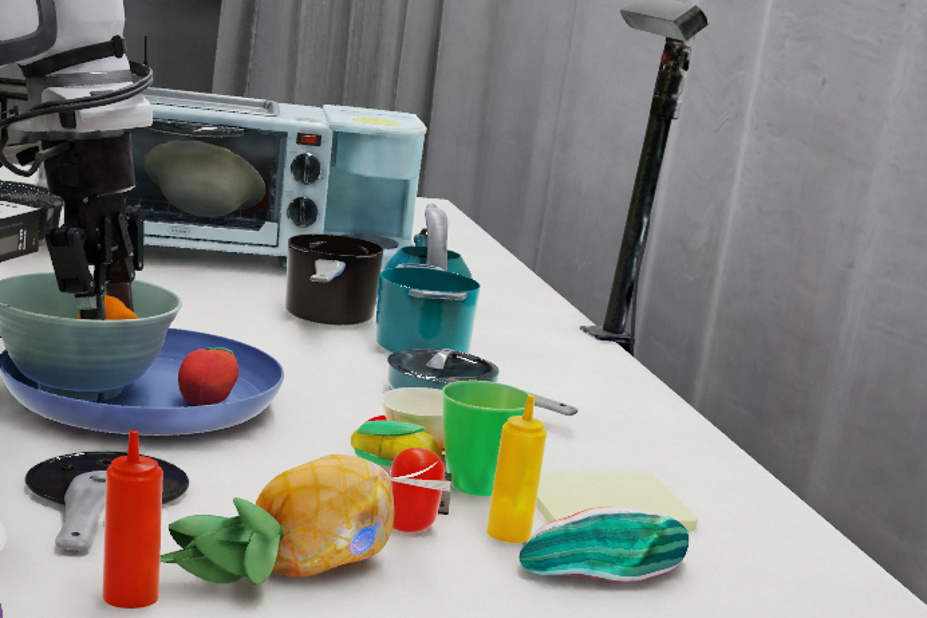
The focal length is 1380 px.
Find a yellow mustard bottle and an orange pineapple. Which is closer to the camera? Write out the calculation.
Yellow mustard bottle: at (523, 479), depth ≈ 104.2 cm
Orange pineapple: at (354, 516), depth ≈ 93.8 cm
Depths: 93.8 < 104.2
Closer to the camera: orange pineapple
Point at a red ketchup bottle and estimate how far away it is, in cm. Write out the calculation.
Pixel: (134, 540)
Endpoints: (130, 608), (136, 430)
Apparent span = √((136 − 130)² + (608 − 430)²) = 178 px
True span ≈ 11.6 cm
Depth = focal length × true span ÷ apparent span = 1380 × 11.6 ÷ 178 = 89.9 cm
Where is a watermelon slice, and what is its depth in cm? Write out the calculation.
Pixel: (642, 538)
Endpoints: (603, 506), (603, 580)
Apparent span = 580 − 506 = 74 px
True span ≈ 5.3 cm
Depth = focal length × true span ÷ apparent span = 1380 × 5.3 ÷ 74 = 98.8 cm
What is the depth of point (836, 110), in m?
1.68
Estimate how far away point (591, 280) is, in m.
2.41
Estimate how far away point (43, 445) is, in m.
1.13
